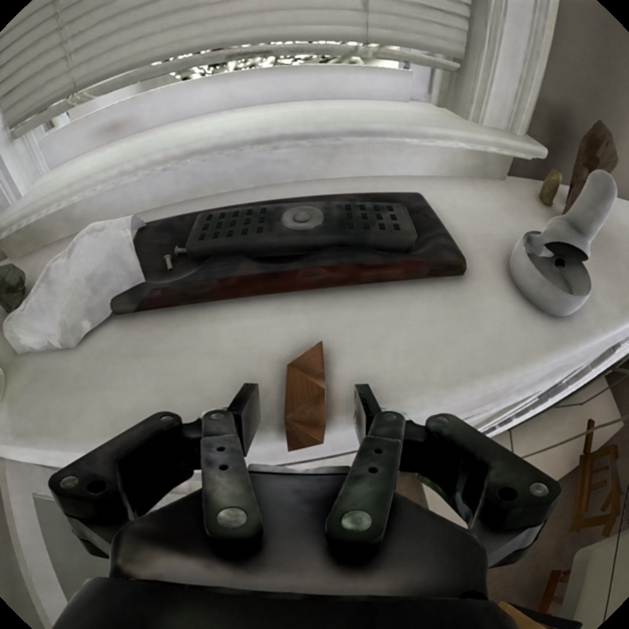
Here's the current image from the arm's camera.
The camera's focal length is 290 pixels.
<question>Who's farther from the camera here, the spot at pixel [6, 433] or the stone @ [553, 185]?</question>
<answer>The stone @ [553, 185] is the farther one.</answer>
<question>Who's farther from the camera here, the black remote @ [398, 232] or the spot at pixel [418, 226]?</question>
<answer>The spot at pixel [418, 226] is the farther one.</answer>
<question>Who's farther from the camera here, the spot at pixel [611, 231] or the white hand controller @ [567, 249]?</question>
<answer>The spot at pixel [611, 231] is the farther one.</answer>
<question>Who's farther from the camera here, the white crumpled sheet @ [102, 248] or the spot at pixel [386, 473]?</question>
<answer>The white crumpled sheet @ [102, 248] is the farther one.</answer>
